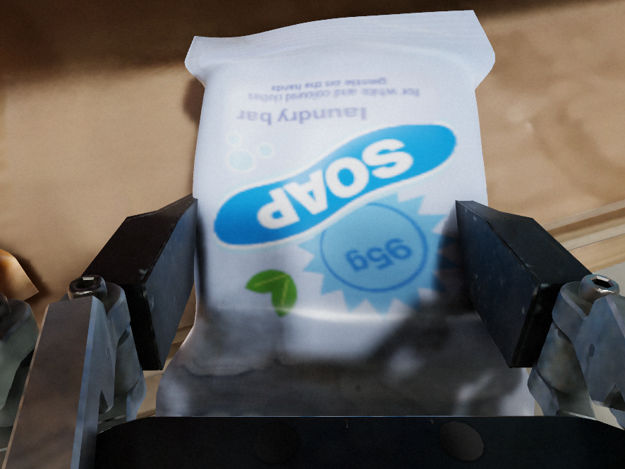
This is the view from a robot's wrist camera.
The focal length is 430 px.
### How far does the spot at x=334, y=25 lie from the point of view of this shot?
150 mm

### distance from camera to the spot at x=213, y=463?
43 mm

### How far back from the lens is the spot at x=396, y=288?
107 mm

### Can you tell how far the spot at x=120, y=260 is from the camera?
79 mm

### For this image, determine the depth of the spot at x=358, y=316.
105 mm

